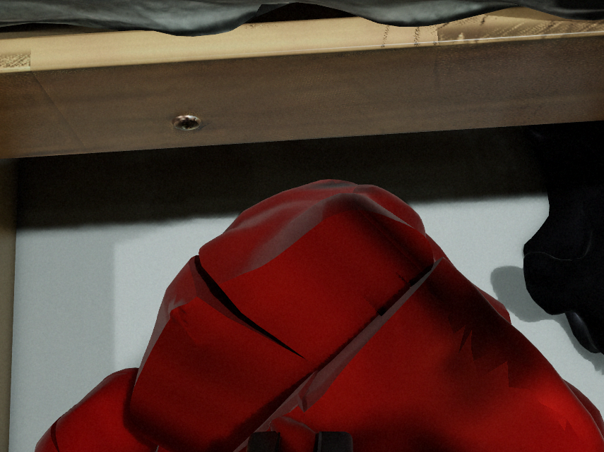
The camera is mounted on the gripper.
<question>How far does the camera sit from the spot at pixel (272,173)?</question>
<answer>Around 81.7 cm.</answer>
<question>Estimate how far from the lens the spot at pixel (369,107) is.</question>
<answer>Around 48.9 cm.</answer>
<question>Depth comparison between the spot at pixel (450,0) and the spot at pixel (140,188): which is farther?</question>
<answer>The spot at pixel (140,188).</answer>
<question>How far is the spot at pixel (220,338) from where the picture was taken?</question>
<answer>Around 23.4 cm.</answer>
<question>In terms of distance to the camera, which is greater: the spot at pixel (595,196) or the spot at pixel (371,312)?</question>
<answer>The spot at pixel (595,196).</answer>
